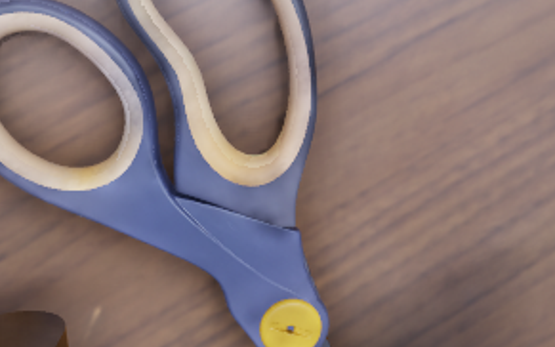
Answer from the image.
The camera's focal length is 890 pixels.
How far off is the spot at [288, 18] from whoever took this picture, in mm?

209 mm

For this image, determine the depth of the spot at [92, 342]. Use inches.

9.4 in

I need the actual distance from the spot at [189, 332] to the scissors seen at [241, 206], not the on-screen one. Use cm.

4.3 cm

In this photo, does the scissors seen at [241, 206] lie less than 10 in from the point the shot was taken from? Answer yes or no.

yes

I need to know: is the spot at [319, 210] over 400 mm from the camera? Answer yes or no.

no

